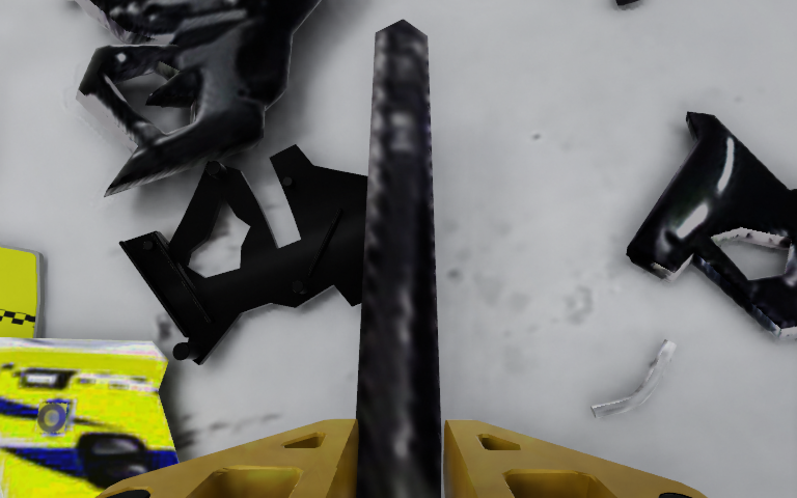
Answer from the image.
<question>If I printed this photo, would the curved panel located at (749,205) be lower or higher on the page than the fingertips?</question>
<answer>The curved panel located at (749,205) is higher in the photo.</answer>
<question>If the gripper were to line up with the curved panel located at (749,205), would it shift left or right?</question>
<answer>I'm going with right.</answer>
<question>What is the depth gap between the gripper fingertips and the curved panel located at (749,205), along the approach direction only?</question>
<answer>Around 0.045m to go.</answer>
